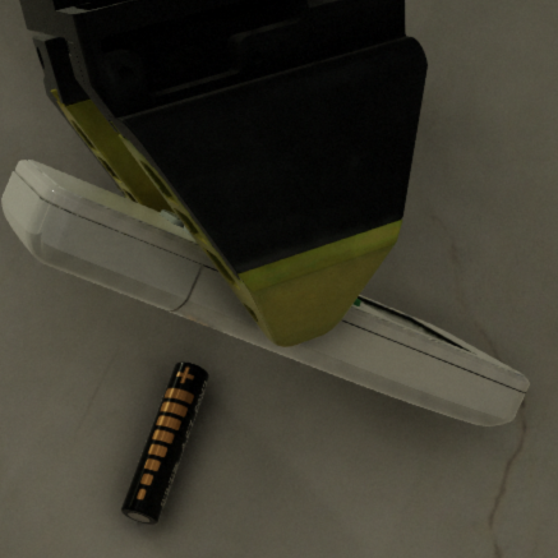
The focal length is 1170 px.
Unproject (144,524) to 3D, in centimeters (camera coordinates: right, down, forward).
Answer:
(-3.5, 6.4, 30.5)

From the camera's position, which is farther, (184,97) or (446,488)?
(446,488)

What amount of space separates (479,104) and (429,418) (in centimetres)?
11.4

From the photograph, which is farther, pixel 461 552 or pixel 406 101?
pixel 461 552

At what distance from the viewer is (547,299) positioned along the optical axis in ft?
1.180

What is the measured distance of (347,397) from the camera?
1.090 feet

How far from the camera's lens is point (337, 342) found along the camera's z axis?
0.876ft

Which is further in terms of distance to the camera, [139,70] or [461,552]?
[461,552]

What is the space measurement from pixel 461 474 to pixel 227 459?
0.218 ft

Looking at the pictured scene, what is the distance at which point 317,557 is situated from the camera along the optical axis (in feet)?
1.017

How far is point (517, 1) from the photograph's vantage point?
0.412 metres

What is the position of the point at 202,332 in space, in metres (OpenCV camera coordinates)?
(-0.022, 0.015, 0.332)

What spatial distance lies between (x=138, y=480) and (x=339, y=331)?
2.85 inches

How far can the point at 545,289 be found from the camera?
14.22 inches

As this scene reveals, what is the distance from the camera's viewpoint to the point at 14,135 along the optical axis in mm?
348

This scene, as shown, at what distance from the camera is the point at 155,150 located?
21.3 centimetres

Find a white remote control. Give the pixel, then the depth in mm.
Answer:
[387, 360], 273 mm
